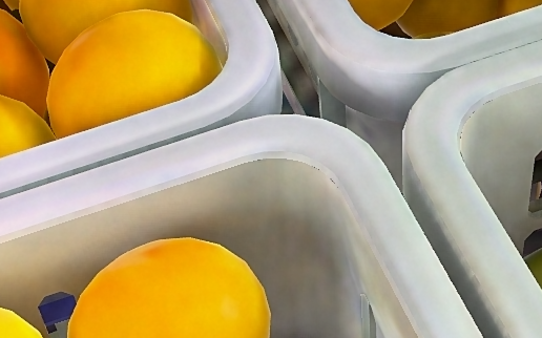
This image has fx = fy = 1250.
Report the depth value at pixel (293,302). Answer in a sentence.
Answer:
Seen from the camera, pixel (293,302) lies at a depth of 43.3 centimetres.
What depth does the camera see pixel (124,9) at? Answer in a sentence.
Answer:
The camera is separated from pixel (124,9) by 43.6 centimetres.
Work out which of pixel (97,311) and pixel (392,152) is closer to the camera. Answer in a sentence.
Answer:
Looking at pixel (97,311) and pixel (392,152), what sits nearer the lens is pixel (97,311).
